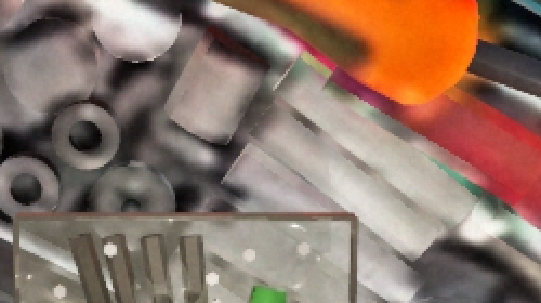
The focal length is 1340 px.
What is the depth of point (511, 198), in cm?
17.4
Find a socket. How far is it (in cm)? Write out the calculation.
Pixel: (236, 78)
Endpoints: (191, 131), (240, 45)
Size in the image = √((240 - 191)² + (131 - 45)²) = 99 px
True size ≈ 1.4 cm
Depth = focal length × true size / size in the image = 1340 × 1.4 / 99 = 18.9 cm
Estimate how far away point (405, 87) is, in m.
0.167
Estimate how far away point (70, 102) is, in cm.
19.4
